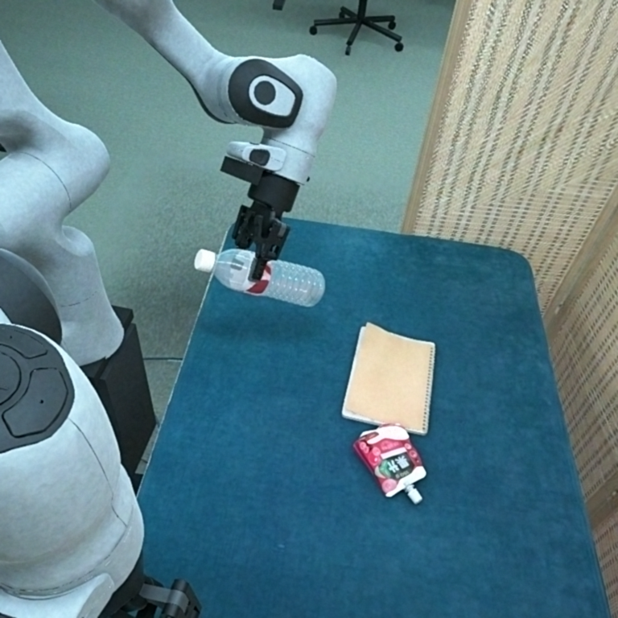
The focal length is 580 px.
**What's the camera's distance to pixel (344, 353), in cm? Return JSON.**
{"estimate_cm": 112.1}

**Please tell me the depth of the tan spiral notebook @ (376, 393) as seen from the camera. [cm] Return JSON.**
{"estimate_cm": 105.0}

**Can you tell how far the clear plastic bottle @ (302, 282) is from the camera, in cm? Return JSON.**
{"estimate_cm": 97.3}

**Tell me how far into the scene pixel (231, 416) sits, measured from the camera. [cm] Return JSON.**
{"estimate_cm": 100.5}

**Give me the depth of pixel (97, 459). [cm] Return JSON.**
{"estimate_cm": 28.1}

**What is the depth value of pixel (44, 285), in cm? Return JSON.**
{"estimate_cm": 37.2}

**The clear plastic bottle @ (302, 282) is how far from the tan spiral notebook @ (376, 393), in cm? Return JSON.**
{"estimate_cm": 25.0}

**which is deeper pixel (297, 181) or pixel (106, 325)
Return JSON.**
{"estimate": "pixel (106, 325)"}

